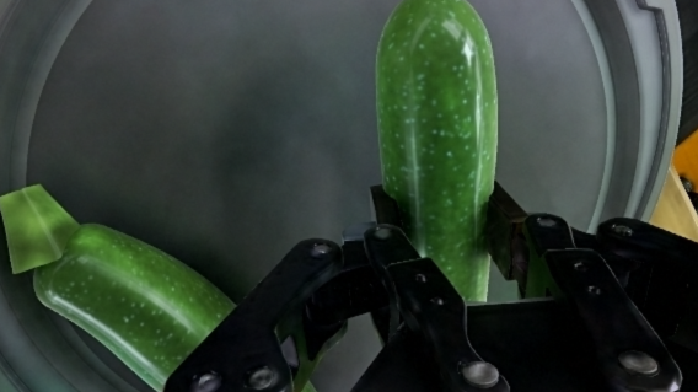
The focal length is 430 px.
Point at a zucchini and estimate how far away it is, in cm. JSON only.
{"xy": [425, 68], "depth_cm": 12.9}
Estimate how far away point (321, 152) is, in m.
0.20
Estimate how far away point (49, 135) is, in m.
0.17
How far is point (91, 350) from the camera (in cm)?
20.4
